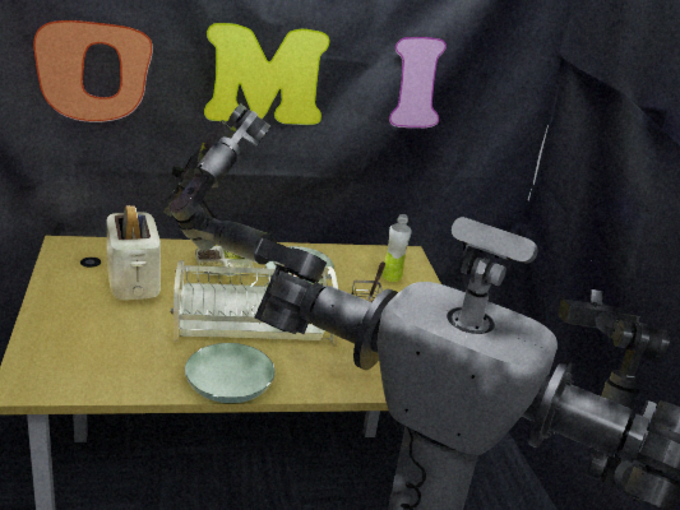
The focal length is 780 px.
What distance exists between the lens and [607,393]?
1714 mm

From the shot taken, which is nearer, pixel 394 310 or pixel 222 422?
pixel 394 310

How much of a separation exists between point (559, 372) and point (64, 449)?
1.830 m

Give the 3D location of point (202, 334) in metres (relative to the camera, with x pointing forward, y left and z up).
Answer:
(1.977, 0.353, -0.204)

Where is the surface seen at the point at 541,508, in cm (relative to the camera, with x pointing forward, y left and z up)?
(263.7, -67.9, -85.4)

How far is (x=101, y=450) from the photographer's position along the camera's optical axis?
2.607 m

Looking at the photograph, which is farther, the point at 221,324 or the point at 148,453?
the point at 148,453

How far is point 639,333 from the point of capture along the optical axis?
1673 mm

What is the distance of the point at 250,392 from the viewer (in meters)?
1.807

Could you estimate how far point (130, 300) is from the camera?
6.860ft

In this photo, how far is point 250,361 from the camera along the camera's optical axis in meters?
1.907

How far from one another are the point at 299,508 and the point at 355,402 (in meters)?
0.831

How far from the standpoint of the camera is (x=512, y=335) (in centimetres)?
145.4

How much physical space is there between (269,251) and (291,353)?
0.350m

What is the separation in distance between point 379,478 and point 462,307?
1.365 m

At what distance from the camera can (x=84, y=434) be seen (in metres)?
2.613

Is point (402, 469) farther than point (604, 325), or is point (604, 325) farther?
point (604, 325)
